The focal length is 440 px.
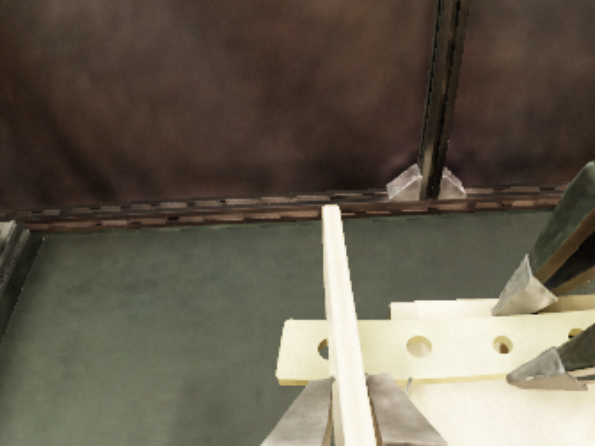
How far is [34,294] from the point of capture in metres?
0.38

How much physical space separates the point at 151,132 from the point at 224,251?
12.5 centimetres

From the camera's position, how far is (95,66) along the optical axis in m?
0.33

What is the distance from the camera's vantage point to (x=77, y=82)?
1.098ft

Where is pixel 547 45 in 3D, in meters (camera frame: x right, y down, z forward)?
(0.204, -0.148, 0.303)

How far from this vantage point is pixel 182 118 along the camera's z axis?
363 mm

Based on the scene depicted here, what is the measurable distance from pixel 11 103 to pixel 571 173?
0.56 metres

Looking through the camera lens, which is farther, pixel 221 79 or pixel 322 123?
pixel 322 123

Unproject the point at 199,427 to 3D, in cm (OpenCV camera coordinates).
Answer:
(-7.1, 14.2, 28.3)

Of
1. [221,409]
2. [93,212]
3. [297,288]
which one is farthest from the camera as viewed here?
[93,212]

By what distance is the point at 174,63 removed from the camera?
0.33 metres

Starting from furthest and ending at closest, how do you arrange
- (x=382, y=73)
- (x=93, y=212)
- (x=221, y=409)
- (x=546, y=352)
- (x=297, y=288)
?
1. (x=93, y=212)
2. (x=297, y=288)
3. (x=382, y=73)
4. (x=221, y=409)
5. (x=546, y=352)

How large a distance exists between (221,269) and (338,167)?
0.457 feet

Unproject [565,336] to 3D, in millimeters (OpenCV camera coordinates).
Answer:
(115, 51, 162)

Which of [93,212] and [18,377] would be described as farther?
[93,212]

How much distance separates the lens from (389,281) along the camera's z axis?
36.2 centimetres

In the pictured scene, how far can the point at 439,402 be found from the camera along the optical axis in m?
0.16

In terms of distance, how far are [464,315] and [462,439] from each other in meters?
0.06

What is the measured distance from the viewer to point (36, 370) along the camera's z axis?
316 mm

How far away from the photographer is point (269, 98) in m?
0.35

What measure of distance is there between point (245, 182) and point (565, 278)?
0.31 meters

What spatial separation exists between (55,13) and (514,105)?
1.295ft

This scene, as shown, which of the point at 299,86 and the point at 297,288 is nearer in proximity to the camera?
the point at 299,86
